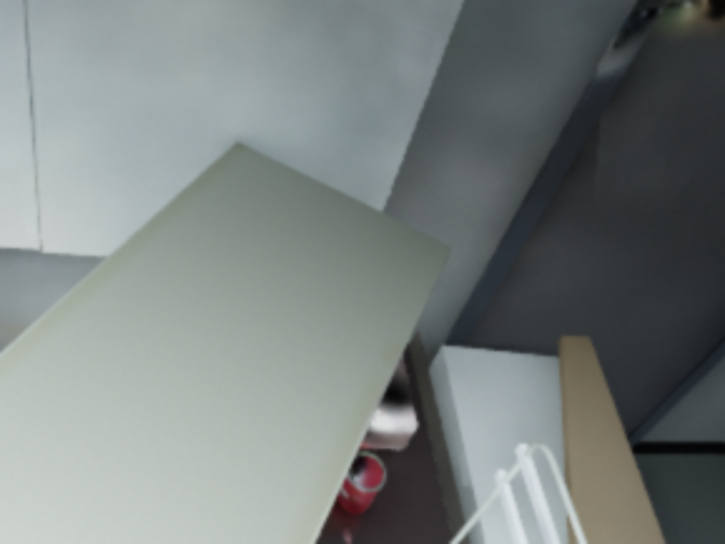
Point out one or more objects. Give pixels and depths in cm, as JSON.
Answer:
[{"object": "beige filing cabinet", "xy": [111, 512], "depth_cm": 65.2}]

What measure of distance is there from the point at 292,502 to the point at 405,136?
62.1 centimetres

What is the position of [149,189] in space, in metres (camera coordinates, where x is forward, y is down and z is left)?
(1.112, -0.144, 0.368)

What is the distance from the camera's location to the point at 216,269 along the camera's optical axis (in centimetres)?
87.0

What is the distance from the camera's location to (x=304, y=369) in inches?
31.90

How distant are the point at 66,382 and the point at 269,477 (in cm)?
23.6

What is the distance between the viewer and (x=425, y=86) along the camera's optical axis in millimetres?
1032

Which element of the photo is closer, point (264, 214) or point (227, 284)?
point (227, 284)

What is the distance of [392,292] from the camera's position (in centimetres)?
92.9

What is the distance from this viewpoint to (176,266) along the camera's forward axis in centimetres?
85.5

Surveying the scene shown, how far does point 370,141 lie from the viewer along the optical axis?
1.10 m

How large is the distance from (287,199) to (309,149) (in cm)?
14.3

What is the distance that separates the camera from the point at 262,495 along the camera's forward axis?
0.70 meters

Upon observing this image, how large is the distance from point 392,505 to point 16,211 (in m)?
1.01

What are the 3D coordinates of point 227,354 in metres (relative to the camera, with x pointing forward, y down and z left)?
(0.793, 0.091, 0.160)

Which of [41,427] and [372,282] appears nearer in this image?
[41,427]

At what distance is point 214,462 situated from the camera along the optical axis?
2.328 feet

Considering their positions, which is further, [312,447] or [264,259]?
[264,259]
